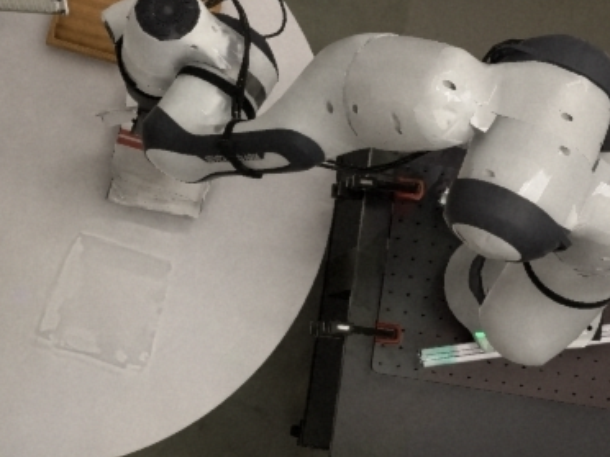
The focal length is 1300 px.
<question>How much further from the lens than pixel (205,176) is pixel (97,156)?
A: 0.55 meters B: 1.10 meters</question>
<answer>A</answer>
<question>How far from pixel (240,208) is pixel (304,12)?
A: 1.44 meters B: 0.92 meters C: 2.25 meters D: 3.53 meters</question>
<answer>B</answer>
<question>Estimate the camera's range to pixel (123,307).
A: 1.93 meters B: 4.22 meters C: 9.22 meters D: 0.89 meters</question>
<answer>A</answer>
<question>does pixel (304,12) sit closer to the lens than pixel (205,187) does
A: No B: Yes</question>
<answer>A</answer>
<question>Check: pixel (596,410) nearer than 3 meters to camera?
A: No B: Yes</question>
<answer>B</answer>
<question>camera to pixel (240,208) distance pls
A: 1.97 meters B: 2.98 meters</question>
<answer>A</answer>
